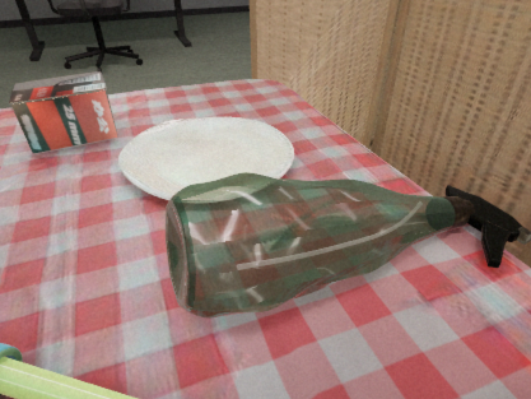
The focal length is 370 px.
Along the camera's viewing axis, the green spray bottle seen at (279,235) is 217 mm out.
The box seen at (73,125) is roughly 64 mm across.
The scene depth at the box seen at (73,125) is 457 mm.
